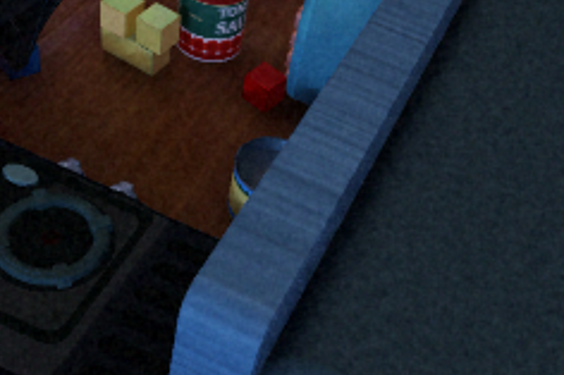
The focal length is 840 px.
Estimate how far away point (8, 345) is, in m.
0.54
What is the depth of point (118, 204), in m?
0.63
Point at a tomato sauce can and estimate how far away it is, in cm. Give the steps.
Location: (221, 29)
Opposite edges: (179, 3), (245, 11)
Apparent span = sqrt((245 - 179)^2 + (11 - 3)^2) = 66 px
True span: about 6.2 cm
Distance from the camera = focal length * true span / apparent span = 840 * 6.2 / 66 = 78.9 cm
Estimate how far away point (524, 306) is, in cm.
30.4
